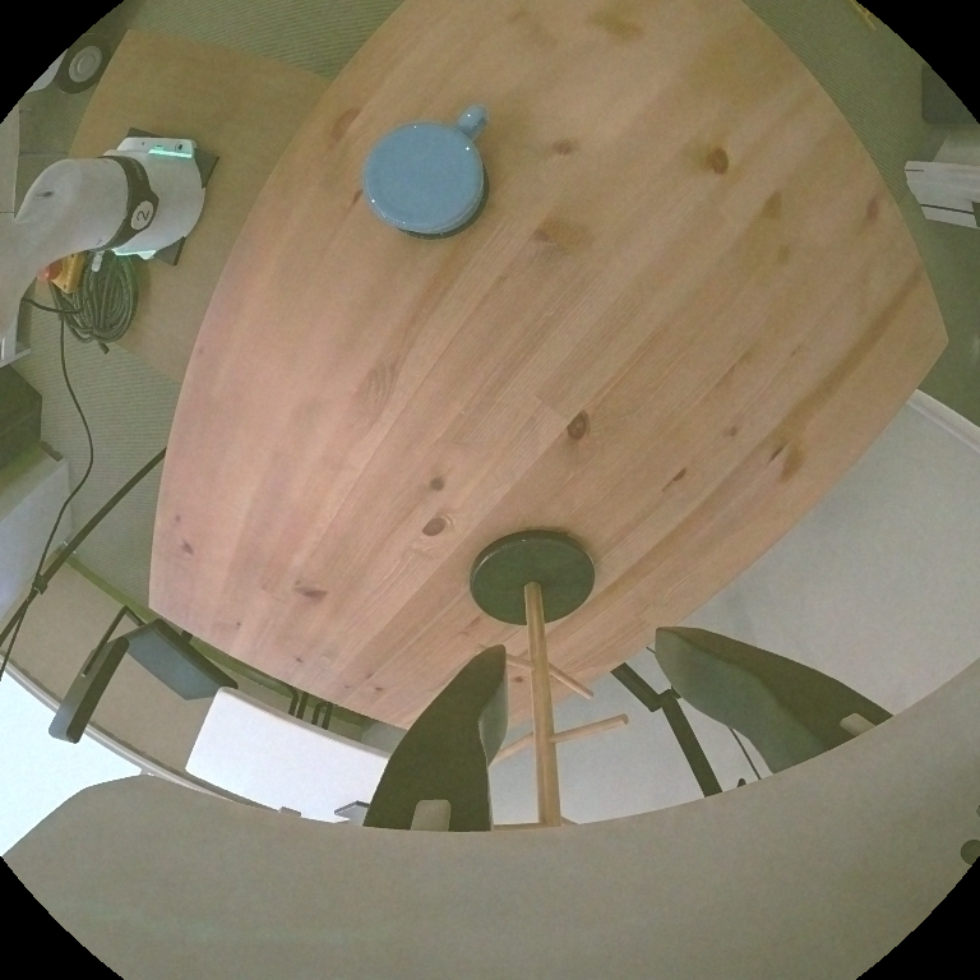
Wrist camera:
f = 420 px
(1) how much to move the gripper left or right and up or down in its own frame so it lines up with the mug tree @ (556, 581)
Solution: right by 0.049 metres and down by 0.046 metres
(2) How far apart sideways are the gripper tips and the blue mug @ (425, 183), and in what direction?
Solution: left by 0.075 metres
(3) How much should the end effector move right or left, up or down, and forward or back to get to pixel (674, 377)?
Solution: right by 0.149 metres, up by 0.175 metres and forward by 0.235 metres
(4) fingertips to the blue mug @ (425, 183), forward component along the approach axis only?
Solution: 0.078 metres
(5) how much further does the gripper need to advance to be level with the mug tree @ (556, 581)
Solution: 0.359 metres
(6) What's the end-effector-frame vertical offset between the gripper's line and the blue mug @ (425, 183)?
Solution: up by 0.262 metres
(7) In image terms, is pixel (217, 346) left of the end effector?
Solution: yes
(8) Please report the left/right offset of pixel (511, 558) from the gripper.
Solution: left by 0.009 metres
